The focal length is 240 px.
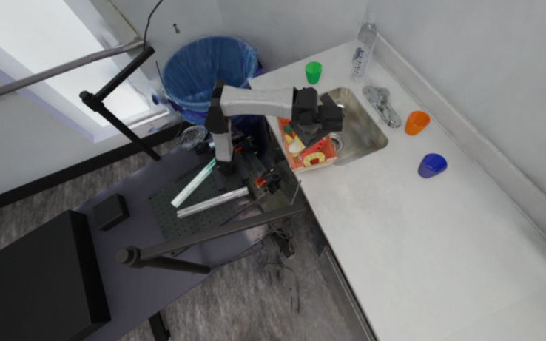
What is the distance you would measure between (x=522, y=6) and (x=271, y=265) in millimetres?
1627

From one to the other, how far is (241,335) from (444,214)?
135.1 centimetres

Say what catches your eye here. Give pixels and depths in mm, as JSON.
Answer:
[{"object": "orange cup", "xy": [413, 123], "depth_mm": 972}, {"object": "clear water bottle", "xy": [360, 50], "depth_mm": 978}, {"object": "green cup", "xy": [314, 74], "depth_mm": 1078}, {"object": "blue cup", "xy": [434, 166], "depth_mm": 873}]

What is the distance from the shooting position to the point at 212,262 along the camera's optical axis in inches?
35.49

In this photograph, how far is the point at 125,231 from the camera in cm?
101.2

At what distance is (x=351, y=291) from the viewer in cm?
81.1

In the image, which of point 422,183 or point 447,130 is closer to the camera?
point 422,183

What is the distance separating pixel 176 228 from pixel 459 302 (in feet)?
3.266

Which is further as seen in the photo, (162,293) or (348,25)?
(348,25)

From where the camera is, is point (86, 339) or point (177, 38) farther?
point (177, 38)

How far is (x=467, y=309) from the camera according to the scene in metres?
0.699

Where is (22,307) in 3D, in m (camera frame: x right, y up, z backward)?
(-0.888, -0.485, -0.848)

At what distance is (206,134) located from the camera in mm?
1149

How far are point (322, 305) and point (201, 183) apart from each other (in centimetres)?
111.0

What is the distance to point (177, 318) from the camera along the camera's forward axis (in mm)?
1567

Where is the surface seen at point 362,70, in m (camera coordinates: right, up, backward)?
(0.404, 0.450, -1.061)

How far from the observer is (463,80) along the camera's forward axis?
820 mm

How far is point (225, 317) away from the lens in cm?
153.4
